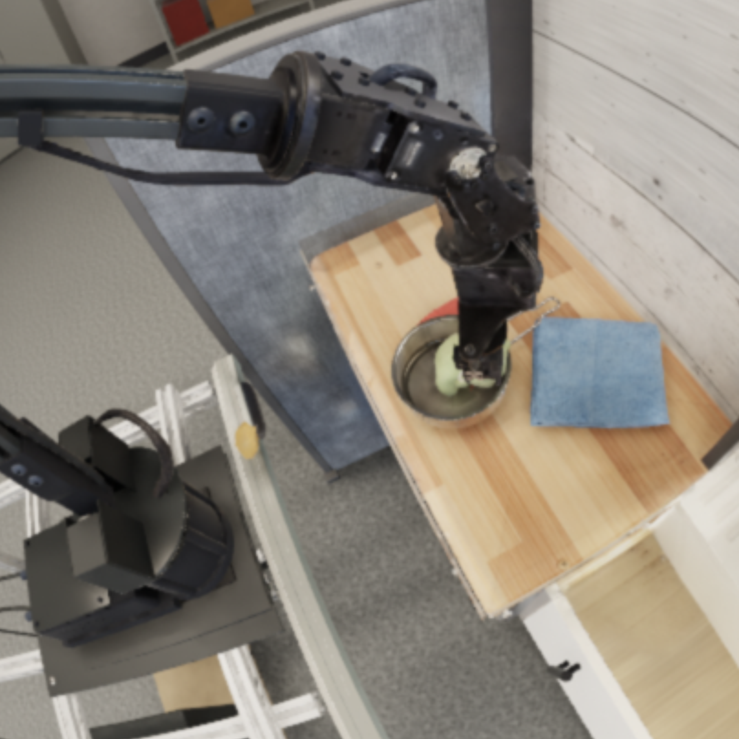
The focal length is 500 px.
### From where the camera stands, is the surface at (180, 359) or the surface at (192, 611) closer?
the surface at (192, 611)

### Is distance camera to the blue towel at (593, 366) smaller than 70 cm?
yes

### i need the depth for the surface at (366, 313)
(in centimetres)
about 47.9 cm

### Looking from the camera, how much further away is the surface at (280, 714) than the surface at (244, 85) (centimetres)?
about 18.0 cm

